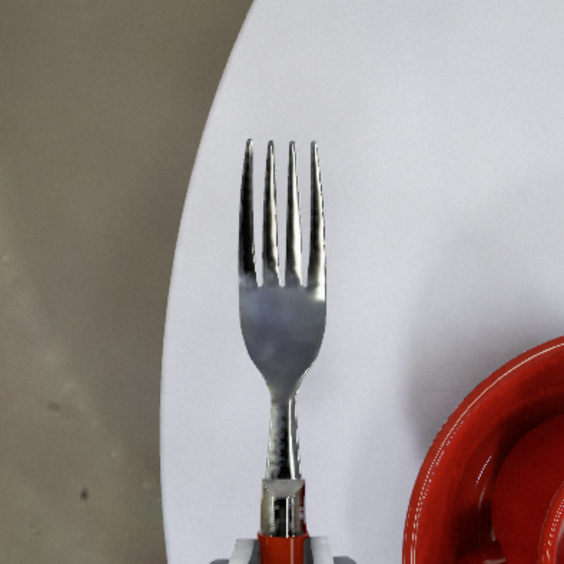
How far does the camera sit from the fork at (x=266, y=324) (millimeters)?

About 198 mm

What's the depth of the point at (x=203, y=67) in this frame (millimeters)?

About 1083 mm

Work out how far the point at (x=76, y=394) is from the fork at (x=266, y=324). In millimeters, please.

About 908 mm

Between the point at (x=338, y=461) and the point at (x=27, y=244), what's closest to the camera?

The point at (x=338, y=461)

